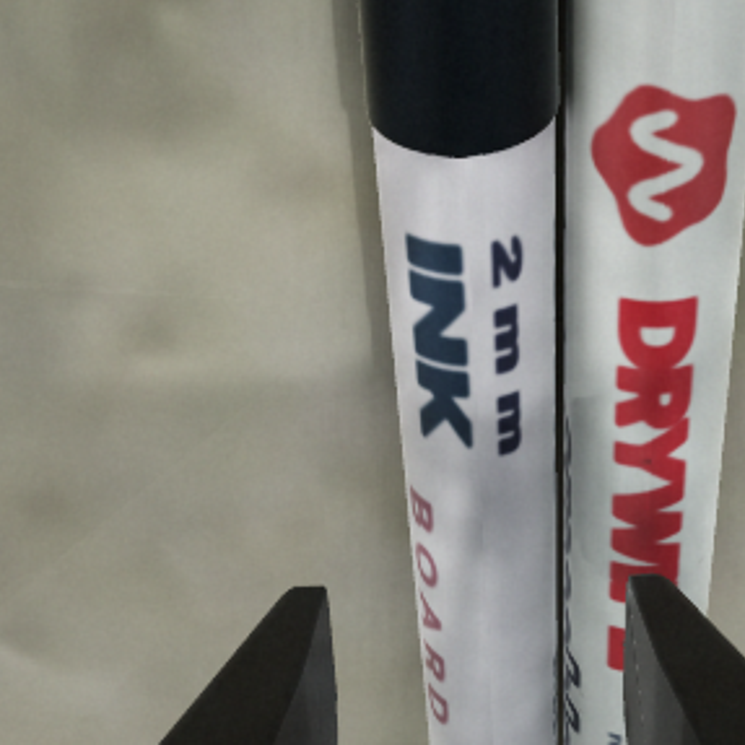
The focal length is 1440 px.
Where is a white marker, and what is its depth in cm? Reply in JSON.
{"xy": [491, 315], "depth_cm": 11.5}
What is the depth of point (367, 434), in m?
0.14
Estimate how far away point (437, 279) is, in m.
0.11
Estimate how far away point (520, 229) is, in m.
0.11
